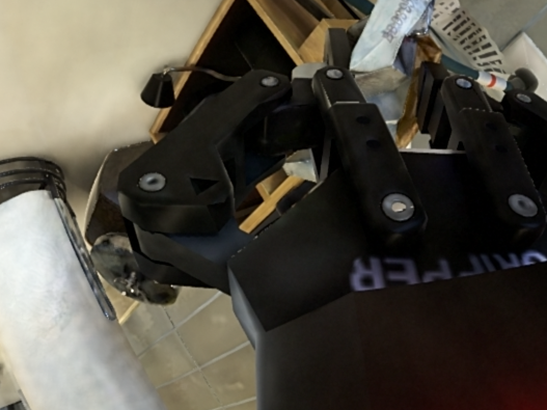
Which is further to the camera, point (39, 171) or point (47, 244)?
point (39, 171)

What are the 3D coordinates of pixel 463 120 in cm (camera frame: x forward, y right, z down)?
(10.1, 4.6, -2.0)

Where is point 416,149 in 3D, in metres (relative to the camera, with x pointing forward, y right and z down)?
(0.102, 0.034, -0.013)

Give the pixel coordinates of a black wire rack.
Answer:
(54,191)

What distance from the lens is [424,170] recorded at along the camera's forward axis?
9.6cm

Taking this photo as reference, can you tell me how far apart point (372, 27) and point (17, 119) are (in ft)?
1.334

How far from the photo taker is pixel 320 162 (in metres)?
0.128

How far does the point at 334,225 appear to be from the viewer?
0.274 ft

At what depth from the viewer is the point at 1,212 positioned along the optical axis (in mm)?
437

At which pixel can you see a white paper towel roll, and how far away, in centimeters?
(77, 358), 40.5 centimeters

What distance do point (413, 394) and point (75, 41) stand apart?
407 millimetres

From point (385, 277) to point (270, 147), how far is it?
0.205ft

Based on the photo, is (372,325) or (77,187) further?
(77,187)

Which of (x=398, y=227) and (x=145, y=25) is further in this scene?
(x=145, y=25)

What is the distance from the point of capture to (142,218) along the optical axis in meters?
0.086

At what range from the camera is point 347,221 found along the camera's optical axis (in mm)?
84

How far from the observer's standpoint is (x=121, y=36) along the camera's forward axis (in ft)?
1.280

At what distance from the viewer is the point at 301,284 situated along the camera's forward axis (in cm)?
7.4

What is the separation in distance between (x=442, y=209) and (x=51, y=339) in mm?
433
